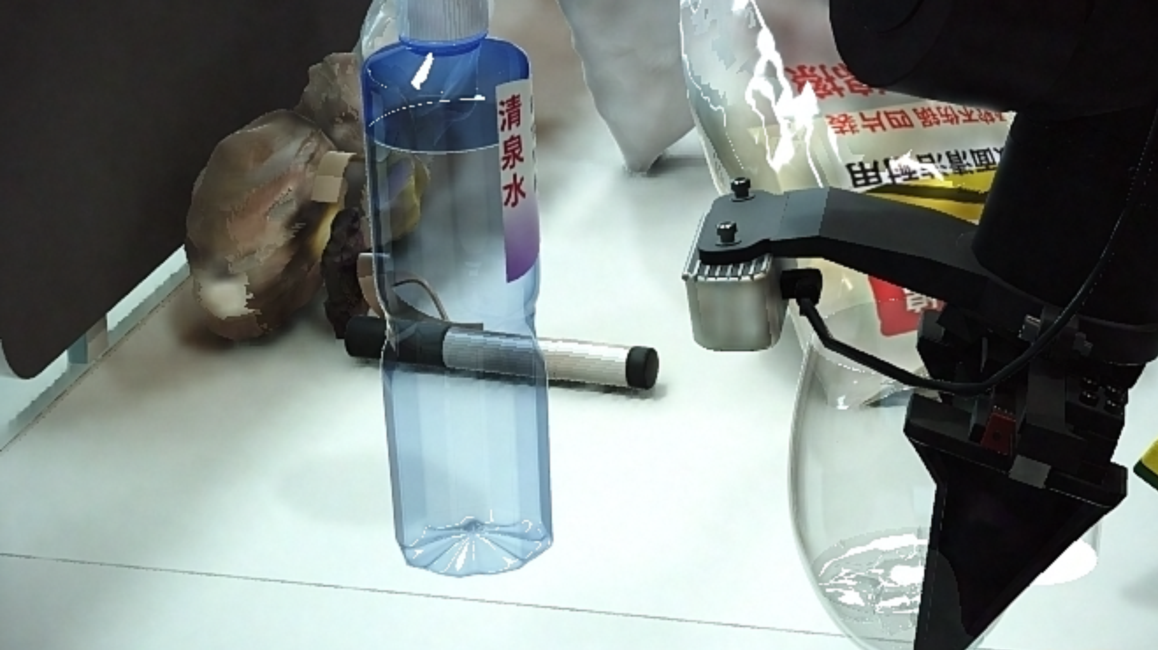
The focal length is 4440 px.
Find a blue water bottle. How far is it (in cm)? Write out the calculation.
Position in the image: (440, 332)
Endpoints: (443, 42), (480, 574)
Apparent size = √((480 − 443)² + (574 − 42)²) = 533 px
Actual size ≈ 20.7 cm
Depth = focal length × actual size ÷ apparent size = 4440 × 20.7 ÷ 533 = 172.4 cm
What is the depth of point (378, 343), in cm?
188.8
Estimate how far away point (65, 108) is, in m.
1.848
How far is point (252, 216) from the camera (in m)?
1.895
